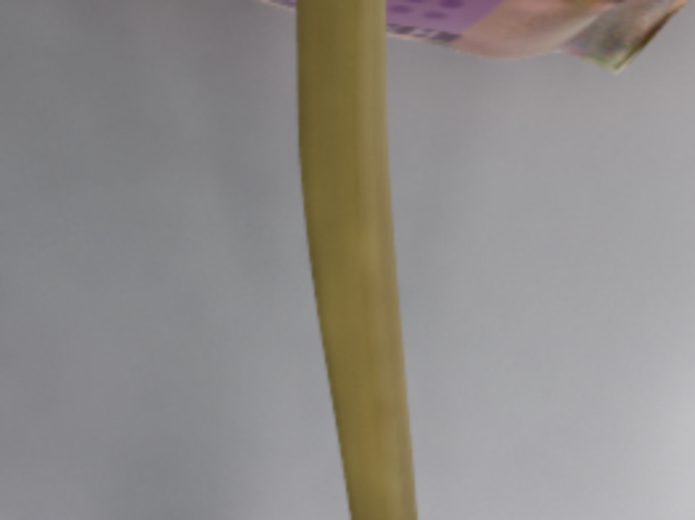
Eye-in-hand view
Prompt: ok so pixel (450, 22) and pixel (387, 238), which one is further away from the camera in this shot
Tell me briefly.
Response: Pixel (450, 22), I'd say.

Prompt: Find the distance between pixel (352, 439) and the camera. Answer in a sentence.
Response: It's about 10.5cm away.

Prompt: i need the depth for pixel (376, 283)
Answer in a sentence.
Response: It's roughly 10.8cm from the lens.

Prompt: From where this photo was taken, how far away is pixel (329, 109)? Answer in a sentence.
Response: The camera is 10.1cm from pixel (329, 109).

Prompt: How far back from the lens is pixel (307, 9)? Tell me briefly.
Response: 10.1cm or so.

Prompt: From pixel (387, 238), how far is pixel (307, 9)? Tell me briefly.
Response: roughly 2.1cm

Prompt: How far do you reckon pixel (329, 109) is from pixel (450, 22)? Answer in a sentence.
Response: It's about 7.0cm.

